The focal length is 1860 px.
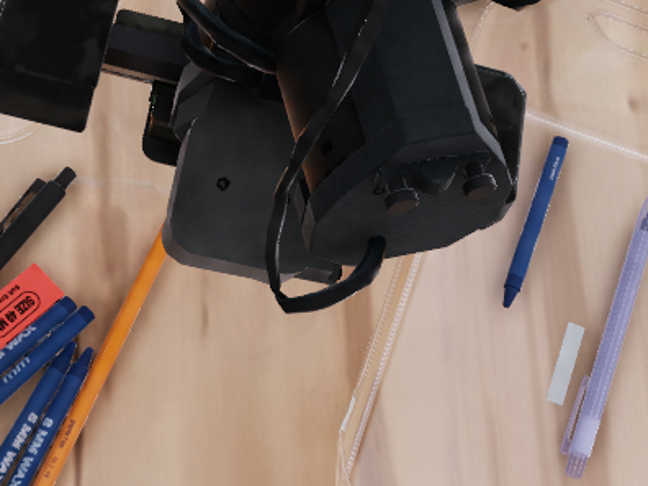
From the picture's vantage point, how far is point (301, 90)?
1.727ft

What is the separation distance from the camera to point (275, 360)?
0.82 m

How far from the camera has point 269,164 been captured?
59.4 centimetres

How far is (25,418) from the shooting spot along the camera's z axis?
789mm

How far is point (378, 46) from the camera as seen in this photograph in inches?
19.86

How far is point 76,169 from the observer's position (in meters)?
0.84

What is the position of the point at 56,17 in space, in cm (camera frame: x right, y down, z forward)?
(-9.0, -7.6, 63.2)

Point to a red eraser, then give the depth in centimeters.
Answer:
(0, 318), 80.2 centimeters

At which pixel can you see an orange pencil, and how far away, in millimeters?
(54, 455), 787 millimeters

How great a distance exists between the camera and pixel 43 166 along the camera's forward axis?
0.83 metres

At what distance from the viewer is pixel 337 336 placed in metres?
0.83

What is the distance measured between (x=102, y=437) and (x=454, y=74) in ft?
1.14

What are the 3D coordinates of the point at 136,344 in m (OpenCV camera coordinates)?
(-0.081, 0.044, 0.815)

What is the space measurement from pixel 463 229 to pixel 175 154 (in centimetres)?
13.8

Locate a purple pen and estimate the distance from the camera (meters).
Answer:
(634, 262), 0.847 meters
